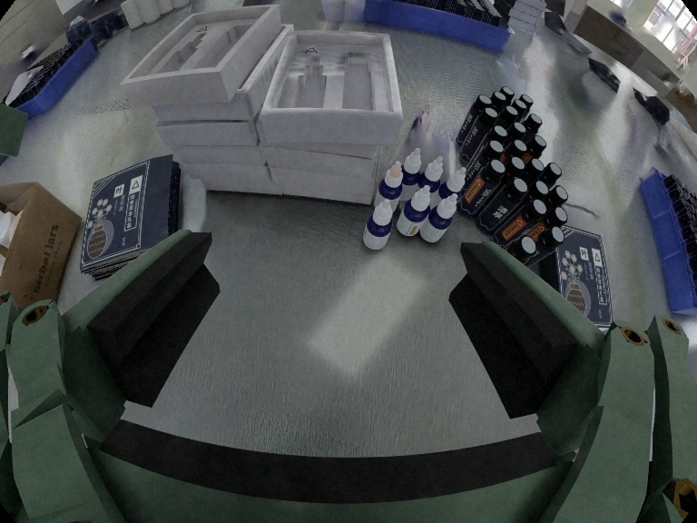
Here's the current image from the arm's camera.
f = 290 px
| side offset from the jaws to the white tray located at <212, 44> | Left by 5.9 in. |
| required lateral move for the dark blue packaging located at <119, 217> | Left. |
| gripper line-up move for point <538, 163> | Right by 11.3 in, up by 0.8 in. |
